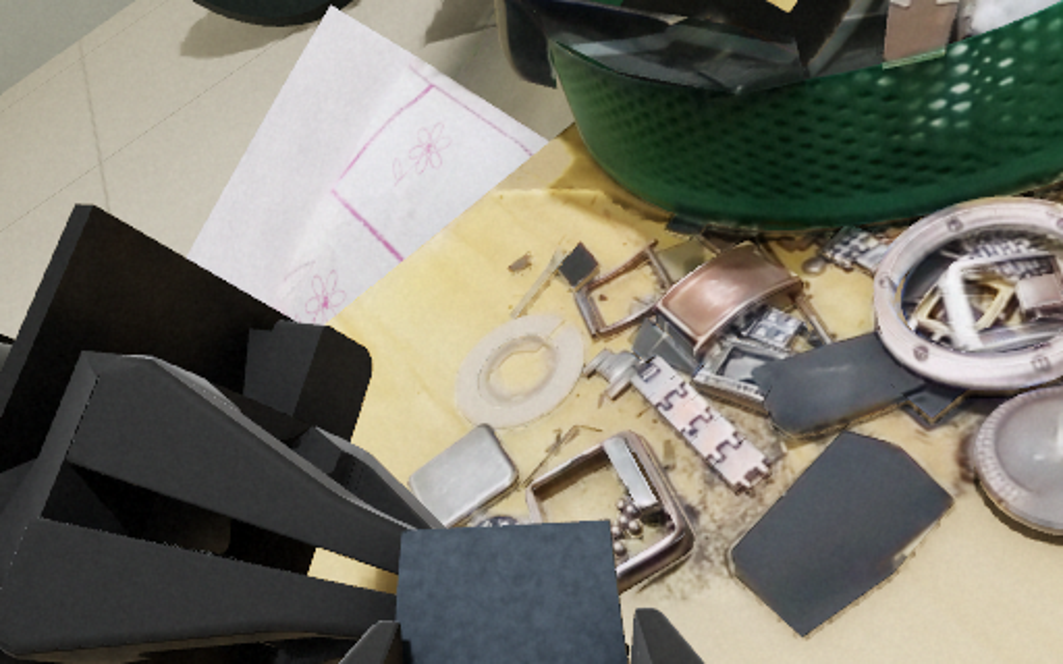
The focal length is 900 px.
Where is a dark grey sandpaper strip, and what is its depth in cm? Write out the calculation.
Pixel: (841, 376)
Endpoints: (764, 406), (900, 366)
Size in the image = sqrt((900 - 764)**2 + (406 - 366)**2) = 142 px
Real size ~ 3.9 cm
Distance from the camera = focal length * real size / size in the image = 900 * 3.9 / 142 = 24.7 cm
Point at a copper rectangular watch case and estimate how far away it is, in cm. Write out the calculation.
Pixel: (717, 306)
Endpoints: (670, 336), (780, 263)
Size in the image = sqrt((780 - 670)**2 + (336 - 263)**2) = 132 px
Real size ~ 4.2 cm
Distance from the camera = focal length * real size / size in the image = 900 * 4.2 / 132 = 28.6 cm
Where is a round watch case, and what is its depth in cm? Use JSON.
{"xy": [918, 241], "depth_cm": 26.9}
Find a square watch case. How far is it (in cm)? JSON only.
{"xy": [644, 565], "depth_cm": 23.8}
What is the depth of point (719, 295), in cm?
28.6
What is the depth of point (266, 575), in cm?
13.1
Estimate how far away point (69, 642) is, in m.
0.13
